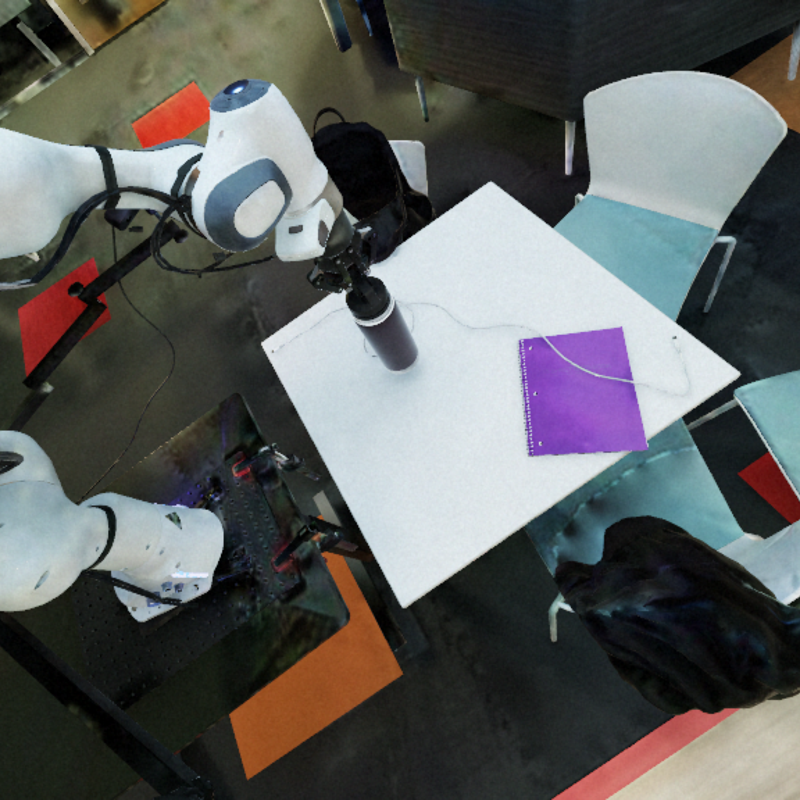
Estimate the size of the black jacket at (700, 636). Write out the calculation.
True size ≈ 39.8 cm
Endpoints: (574, 561), (796, 694)
Size in pixels = √((796 - 574)² + (694 - 561)²) = 259 px
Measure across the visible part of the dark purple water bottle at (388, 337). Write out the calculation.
True size ≈ 8.2 cm
Endpoints: (372, 347), (408, 326)
Size in pixels = √((408 - 372)² + (347 - 326)²) = 42 px
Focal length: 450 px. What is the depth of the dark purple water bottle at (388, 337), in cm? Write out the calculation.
Depth = focal length · true size / size in pixels = 450 · 8.2 / 42 = 87.9 cm
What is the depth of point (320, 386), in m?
1.10
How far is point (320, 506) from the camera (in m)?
1.68
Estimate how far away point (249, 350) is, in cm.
221.3
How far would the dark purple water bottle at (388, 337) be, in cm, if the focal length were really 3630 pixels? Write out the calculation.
Depth = focal length · true size / size in pixels = 3630 · 8.2 / 42 = 708.7 cm
